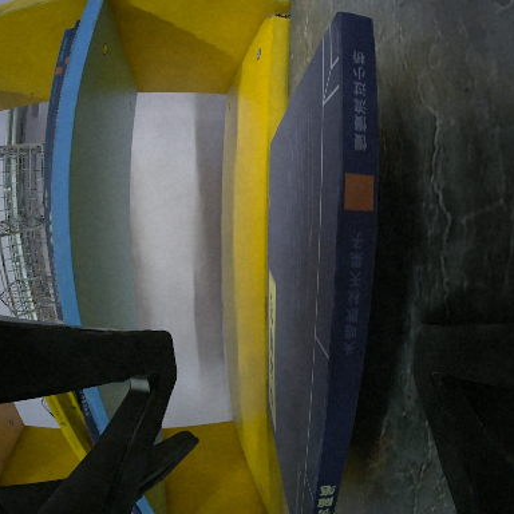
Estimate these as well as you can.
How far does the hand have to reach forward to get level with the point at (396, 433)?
About 0.9 centimetres
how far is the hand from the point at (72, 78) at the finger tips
About 19.1 centimetres
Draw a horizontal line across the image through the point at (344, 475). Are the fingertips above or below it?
Above
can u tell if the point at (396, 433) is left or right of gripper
Right
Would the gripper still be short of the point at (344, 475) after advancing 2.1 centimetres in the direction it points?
Yes
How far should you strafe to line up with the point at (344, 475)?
Right by 2.5 centimetres
